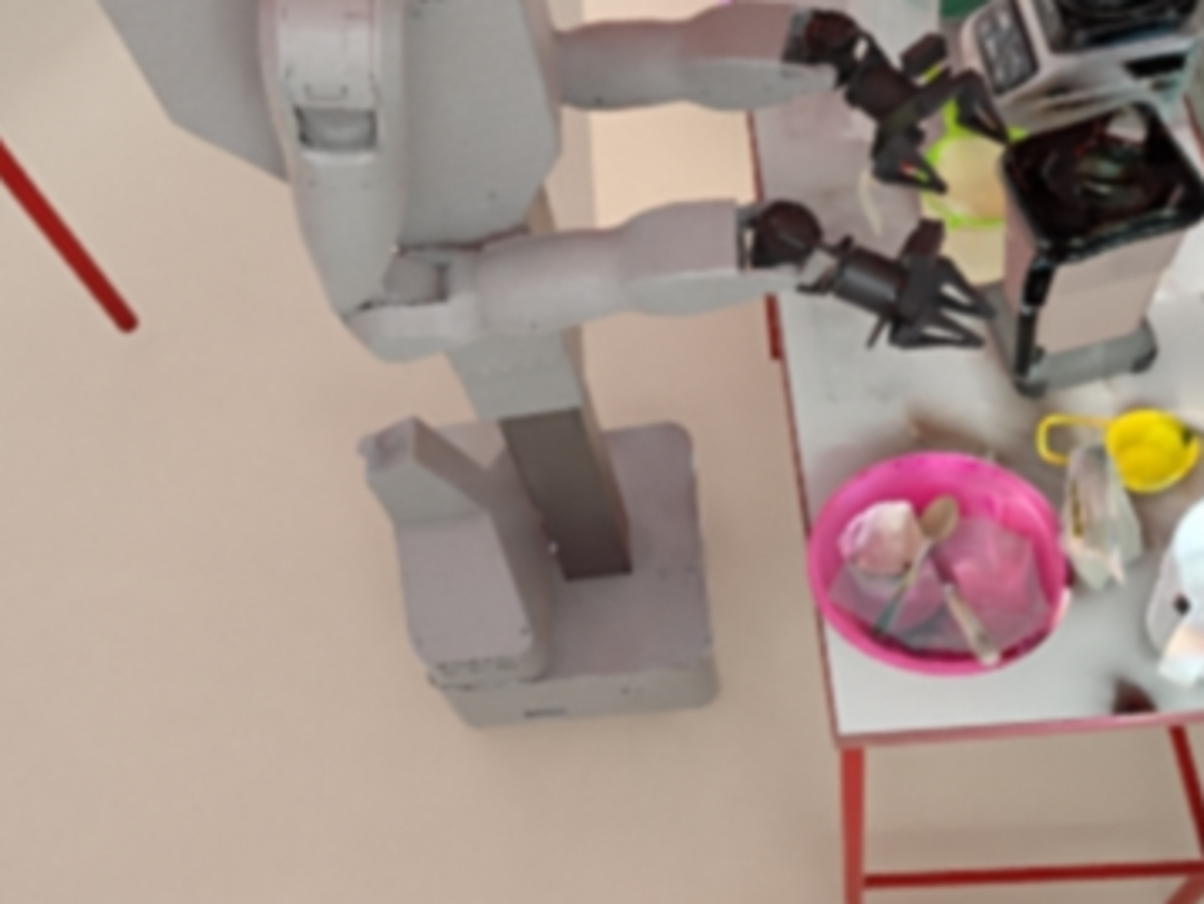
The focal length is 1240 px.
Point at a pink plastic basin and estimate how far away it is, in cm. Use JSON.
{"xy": [976, 492], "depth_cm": 125.7}
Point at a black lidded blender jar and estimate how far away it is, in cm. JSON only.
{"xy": [1050, 341], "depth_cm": 130.8}
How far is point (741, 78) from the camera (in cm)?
141.5
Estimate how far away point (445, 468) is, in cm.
197.3
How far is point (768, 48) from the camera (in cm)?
138.8
